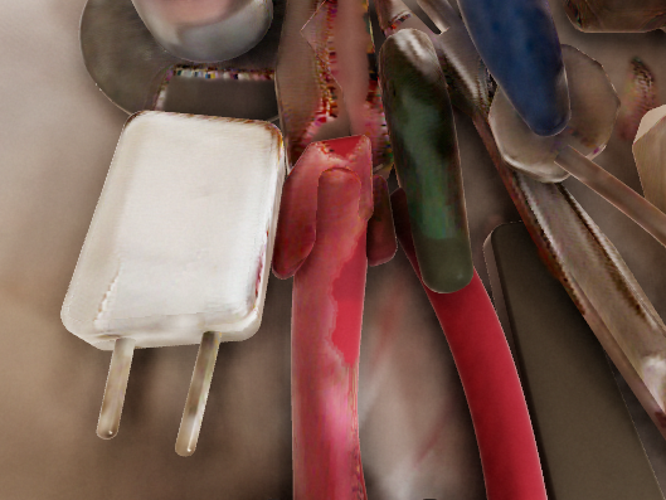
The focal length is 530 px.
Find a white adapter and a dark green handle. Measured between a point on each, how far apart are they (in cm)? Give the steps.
White adapter: at (147, 223), depth ≈ 12.4 cm
Dark green handle: at (412, 125), depth ≈ 13.6 cm
Gap across the image ≈ 7.0 cm
Depth gap = 13.6 - 12.4 = 1.2 cm
Total distance = √(gap across the image² + depth gap²) = √(7.0² + 1.2²) = 7.1 cm
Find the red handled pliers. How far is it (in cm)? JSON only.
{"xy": [330, 165], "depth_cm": 13.2}
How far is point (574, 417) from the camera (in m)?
0.120
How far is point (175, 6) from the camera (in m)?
0.131
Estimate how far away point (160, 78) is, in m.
0.158
